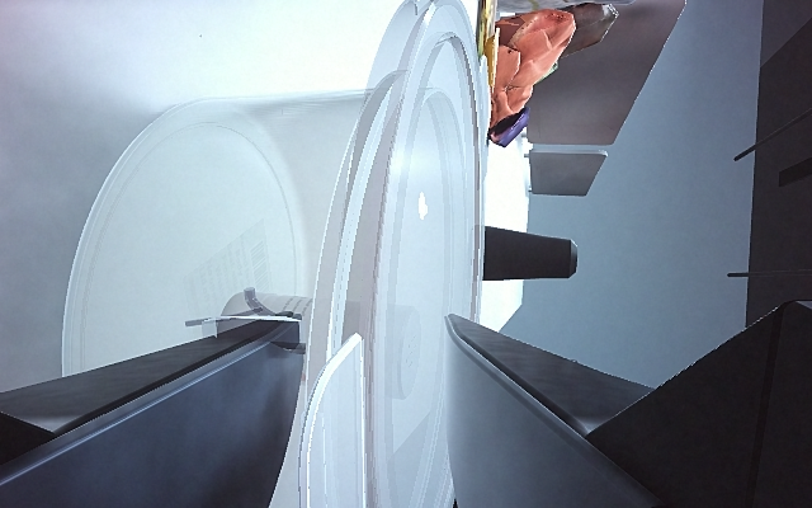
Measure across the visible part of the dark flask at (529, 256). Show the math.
Physical span ≈ 6.9 cm
Edges: (529, 233), (529, 279)
Span in the image = 279 − 233 = 46 px
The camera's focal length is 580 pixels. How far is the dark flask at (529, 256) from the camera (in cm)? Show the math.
Depth = focal length × physical span ÷ span in the image = 580 × 6.9 ÷ 46 = 87.0 cm
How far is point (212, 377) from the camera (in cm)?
6.1
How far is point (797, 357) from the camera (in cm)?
2.3
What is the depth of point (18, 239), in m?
0.125
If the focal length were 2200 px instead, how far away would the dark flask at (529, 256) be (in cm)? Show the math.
Depth = focal length × physical span ÷ span in the image = 2200 × 6.9 ÷ 46 = 330.0 cm
